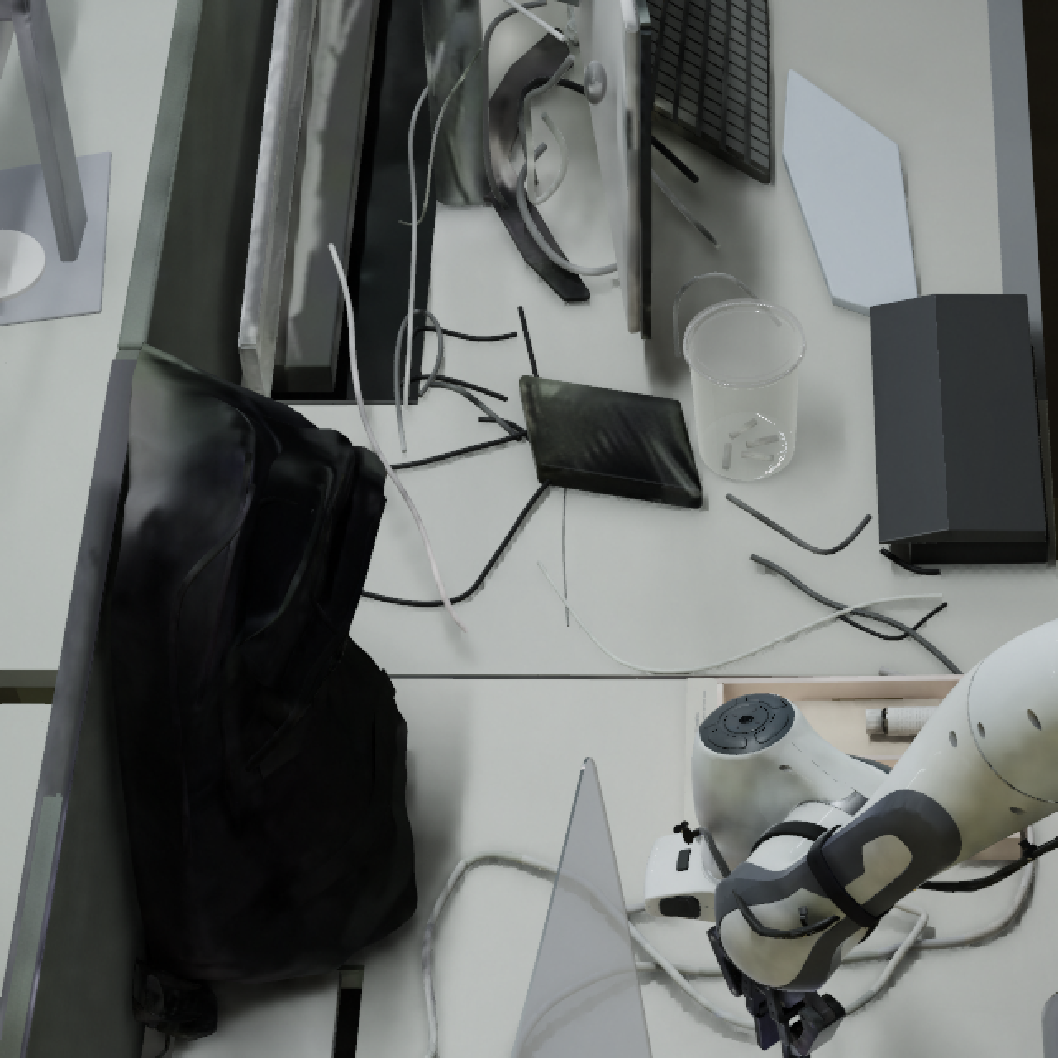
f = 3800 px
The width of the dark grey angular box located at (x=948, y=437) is 0.15 m.
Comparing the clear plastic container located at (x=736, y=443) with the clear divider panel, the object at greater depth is the clear plastic container.
